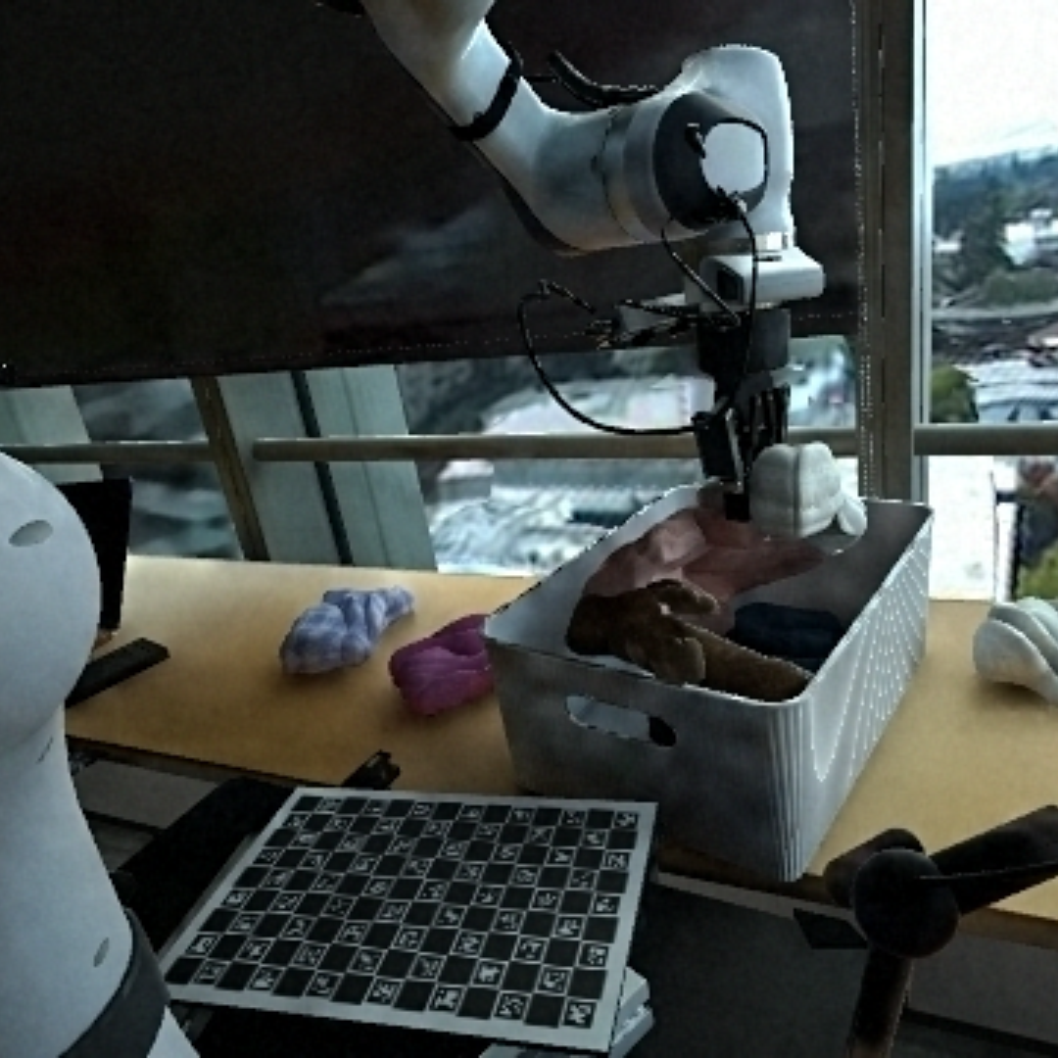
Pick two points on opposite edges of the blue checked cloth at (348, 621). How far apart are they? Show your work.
True size ≈ 15.5 cm
Edge pixels: (299, 671), (383, 587)
Apparent size = √((383 - 299)² + (671 - 587)²) = 119 px
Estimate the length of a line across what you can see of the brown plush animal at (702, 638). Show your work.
True size ≈ 17.9 cm
Edge pixels: (578, 602), (807, 670)
Apparent size = √((807 - 578)² + (670 - 602)²) = 239 px
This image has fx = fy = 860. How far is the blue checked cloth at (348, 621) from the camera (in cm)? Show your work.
Depth = focal length · true size / apparent size = 860 · 15.5 / 119 = 112.0 cm
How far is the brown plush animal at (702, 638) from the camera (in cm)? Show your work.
Depth = focal length · true size / apparent size = 860 · 17.9 / 239 = 64.4 cm
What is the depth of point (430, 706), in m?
0.906
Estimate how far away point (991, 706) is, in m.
0.796
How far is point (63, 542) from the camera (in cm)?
25.0
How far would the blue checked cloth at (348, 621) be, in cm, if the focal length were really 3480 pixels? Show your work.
Depth = focal length · true size / apparent size = 3480 · 15.5 / 119 = 453.3 cm
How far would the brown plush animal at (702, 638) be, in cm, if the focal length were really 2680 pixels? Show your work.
Depth = focal length · true size / apparent size = 2680 · 17.9 / 239 = 200.7 cm
